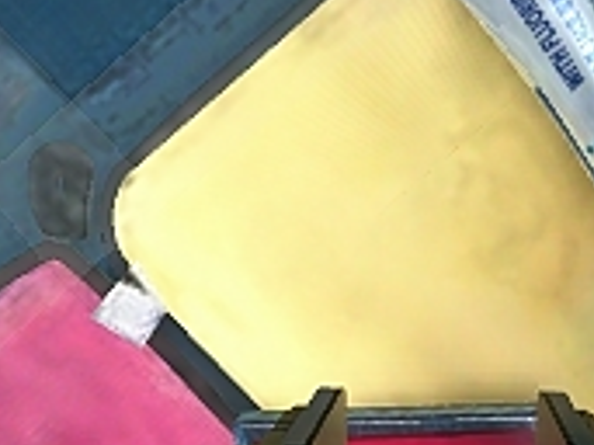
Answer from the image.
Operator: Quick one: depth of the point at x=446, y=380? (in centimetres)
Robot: 21.4
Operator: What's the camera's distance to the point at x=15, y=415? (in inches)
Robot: 10.6
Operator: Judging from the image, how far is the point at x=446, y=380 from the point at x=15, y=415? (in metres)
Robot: 0.184
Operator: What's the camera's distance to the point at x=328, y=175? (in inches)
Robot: 8.6
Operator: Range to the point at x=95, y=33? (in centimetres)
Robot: 24.4
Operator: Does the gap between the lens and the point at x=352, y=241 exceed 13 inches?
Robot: no
